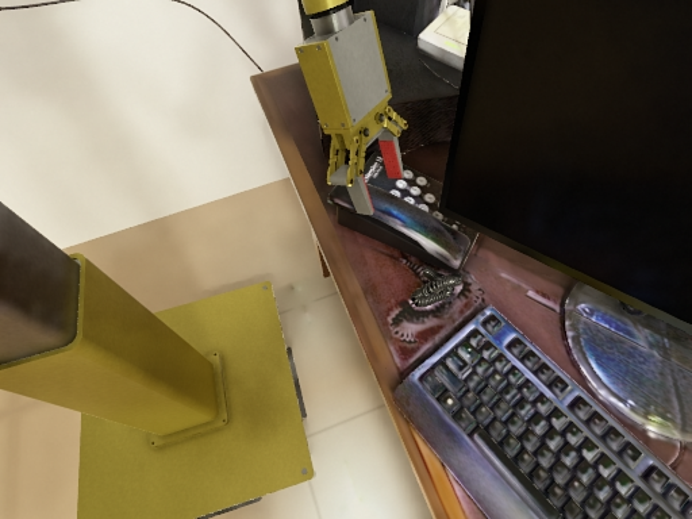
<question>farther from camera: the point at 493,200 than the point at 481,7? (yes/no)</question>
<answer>yes</answer>
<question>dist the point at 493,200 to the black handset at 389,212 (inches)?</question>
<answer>5.6</answer>
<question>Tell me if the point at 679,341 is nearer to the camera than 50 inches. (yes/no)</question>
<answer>yes</answer>
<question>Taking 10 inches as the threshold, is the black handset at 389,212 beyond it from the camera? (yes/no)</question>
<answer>yes</answer>
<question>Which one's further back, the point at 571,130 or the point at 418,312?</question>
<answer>point at 418,312</answer>
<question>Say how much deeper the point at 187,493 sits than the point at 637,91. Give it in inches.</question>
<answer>23.1</answer>
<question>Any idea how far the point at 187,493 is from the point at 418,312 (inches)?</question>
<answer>27.1</answer>
